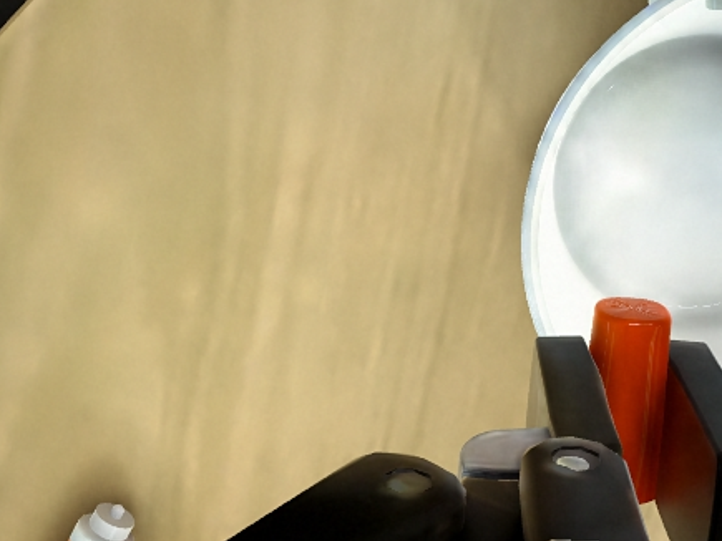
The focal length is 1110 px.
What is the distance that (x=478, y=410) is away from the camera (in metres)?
0.288

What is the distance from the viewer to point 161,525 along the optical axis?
302mm

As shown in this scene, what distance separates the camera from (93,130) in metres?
0.282

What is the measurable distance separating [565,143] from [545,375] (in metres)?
0.125

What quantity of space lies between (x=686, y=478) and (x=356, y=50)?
159mm

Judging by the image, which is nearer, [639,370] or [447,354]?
[639,370]

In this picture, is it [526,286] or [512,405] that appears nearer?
[526,286]

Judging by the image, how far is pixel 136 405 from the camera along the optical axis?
29.5 cm

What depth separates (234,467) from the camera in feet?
0.973

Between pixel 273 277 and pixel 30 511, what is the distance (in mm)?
94

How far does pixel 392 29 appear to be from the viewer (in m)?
0.271

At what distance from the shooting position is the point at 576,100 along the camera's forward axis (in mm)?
184

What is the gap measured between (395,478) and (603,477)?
22mm

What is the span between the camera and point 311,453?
11.58 inches

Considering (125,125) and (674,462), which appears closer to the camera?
(674,462)

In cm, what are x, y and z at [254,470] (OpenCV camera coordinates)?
(-2.8, 5.3, 29.6)

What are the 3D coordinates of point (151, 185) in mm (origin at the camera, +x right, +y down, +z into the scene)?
(-53, -22, 283)

